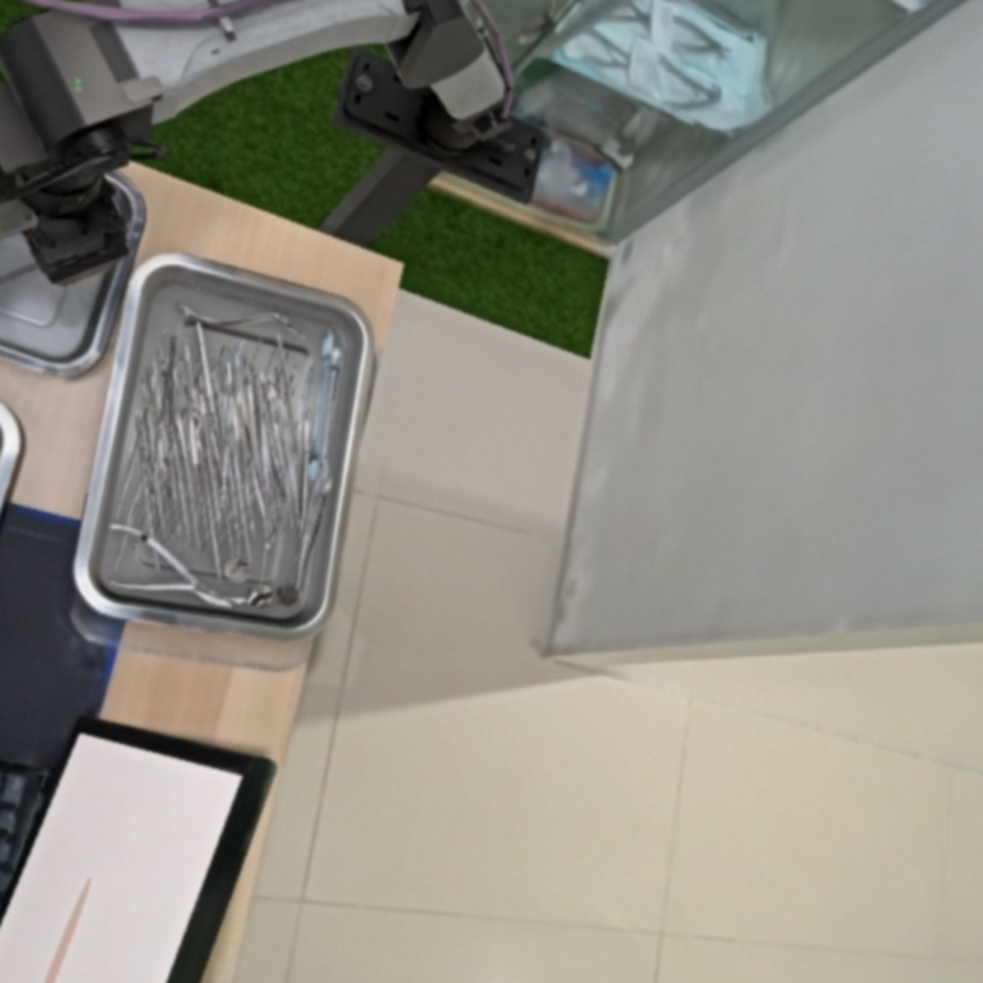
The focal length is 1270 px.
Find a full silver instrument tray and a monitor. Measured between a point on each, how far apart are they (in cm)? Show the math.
Full silver instrument tray: pixel (293, 624), depth ≈ 110.5 cm
Monitor: pixel (152, 894), depth ≈ 77.2 cm
Gap across the image ≈ 13.1 cm
Depth gap = 110.5 - 77.2 = 33.3 cm
Distance = sqrt(gap across the image^2 + depth gap^2) = sqrt(13.1^2 + 33.3^2) = 35.8 cm
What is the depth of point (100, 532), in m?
1.05
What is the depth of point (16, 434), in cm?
101.1
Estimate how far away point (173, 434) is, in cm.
108.4
